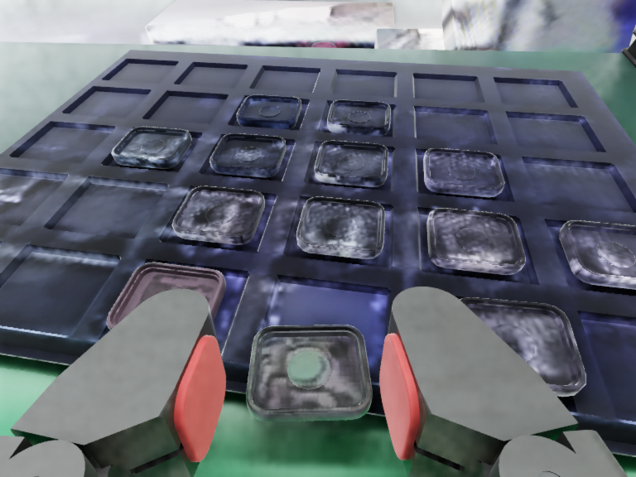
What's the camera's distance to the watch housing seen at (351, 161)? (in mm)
roughly 247 mm

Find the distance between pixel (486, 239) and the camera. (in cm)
roughly 19.8 cm

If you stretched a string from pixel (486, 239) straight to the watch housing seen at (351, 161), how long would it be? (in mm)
roughly 101 mm

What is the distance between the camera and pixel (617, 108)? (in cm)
roughly 32.3 cm

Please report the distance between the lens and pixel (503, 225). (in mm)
roughly 205 mm

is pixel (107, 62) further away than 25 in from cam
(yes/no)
no

